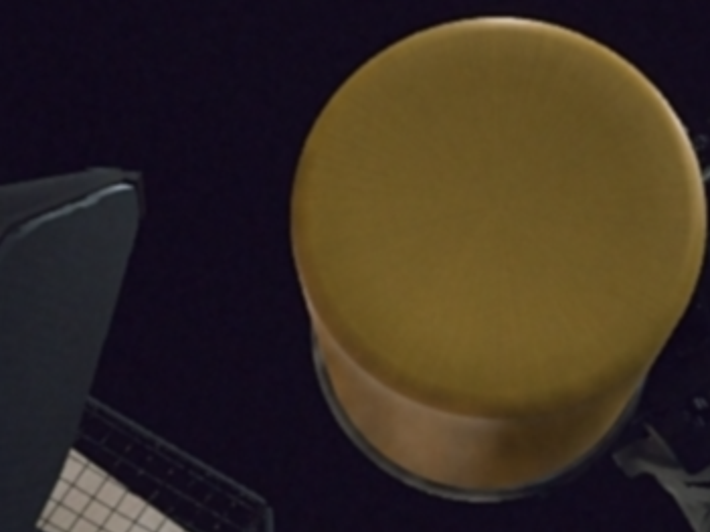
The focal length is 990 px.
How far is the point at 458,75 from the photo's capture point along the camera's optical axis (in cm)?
14.2

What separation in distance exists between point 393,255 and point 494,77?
0.030 m

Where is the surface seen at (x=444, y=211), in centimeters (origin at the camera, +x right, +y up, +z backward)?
(1.3, 0.8, -13.8)

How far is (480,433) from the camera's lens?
14.7 centimetres

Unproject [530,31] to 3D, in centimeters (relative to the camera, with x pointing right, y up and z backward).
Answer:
(2.6, 3.4, -14.2)

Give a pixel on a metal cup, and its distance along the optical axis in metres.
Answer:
(435, 249), 0.137 metres

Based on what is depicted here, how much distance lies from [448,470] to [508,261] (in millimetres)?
80

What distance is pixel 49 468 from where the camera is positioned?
95mm

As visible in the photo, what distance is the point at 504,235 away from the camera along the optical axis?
0.448 feet

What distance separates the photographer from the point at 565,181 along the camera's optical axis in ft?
0.450

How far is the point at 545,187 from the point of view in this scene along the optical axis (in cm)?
13.7

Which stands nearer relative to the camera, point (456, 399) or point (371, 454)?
point (456, 399)

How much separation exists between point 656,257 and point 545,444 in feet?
0.149

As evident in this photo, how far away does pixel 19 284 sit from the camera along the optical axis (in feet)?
0.276

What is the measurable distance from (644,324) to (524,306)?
0.016 m

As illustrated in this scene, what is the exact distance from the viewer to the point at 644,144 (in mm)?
137

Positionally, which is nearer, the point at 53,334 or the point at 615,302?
the point at 53,334

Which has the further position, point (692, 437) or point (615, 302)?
point (692, 437)
